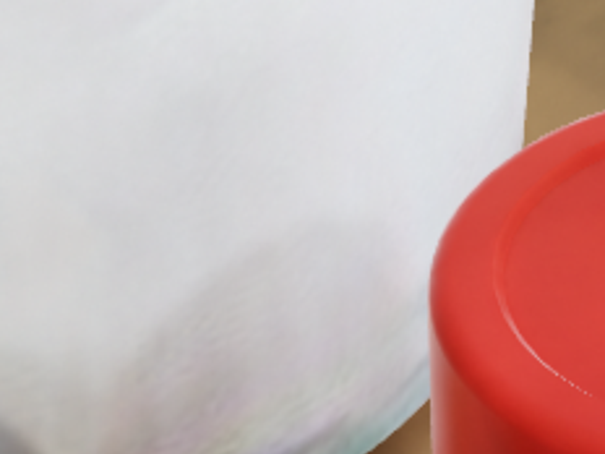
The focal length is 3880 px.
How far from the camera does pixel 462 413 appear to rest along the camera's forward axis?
29.8 centimetres

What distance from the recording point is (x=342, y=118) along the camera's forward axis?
457mm

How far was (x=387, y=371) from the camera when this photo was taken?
49.0 centimetres

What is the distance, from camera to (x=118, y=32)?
0.428 m

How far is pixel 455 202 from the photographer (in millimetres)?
488

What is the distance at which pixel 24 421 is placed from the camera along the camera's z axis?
0.459 metres

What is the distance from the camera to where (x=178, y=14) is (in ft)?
1.413

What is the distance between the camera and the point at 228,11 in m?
0.435
